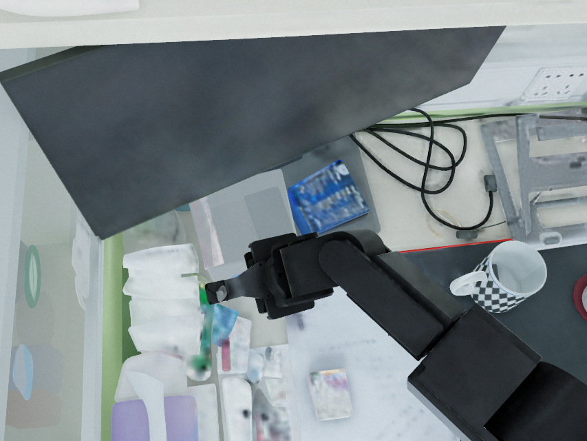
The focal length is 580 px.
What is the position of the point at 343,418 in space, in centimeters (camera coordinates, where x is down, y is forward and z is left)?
(26.3, 77.3, -6.7)

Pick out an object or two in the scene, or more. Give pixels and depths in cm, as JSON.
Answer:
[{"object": "grey metal laptop stand", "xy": [526, 227], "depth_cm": 90.9}, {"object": "blue small box", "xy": [317, 196], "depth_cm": 86.8}]

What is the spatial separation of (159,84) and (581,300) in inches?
27.75

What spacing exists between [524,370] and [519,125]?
49.9cm

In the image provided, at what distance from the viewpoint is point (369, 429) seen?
2.526 feet

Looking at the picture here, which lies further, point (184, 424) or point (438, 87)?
point (438, 87)

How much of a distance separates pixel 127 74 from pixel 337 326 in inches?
19.34

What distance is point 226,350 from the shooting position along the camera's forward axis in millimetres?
790

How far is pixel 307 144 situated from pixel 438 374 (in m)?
0.341

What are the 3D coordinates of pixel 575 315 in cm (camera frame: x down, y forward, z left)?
(14.0, 86.7, -41.8)

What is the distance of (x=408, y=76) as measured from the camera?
28.54 inches

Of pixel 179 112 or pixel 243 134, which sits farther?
pixel 243 134

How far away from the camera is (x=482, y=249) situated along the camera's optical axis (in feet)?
2.955

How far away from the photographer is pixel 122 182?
0.607 meters

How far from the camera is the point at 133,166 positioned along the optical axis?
59.0 cm

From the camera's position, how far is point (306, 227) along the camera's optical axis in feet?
2.842

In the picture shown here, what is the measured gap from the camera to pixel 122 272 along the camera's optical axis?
792 mm

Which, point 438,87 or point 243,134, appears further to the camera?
point 438,87
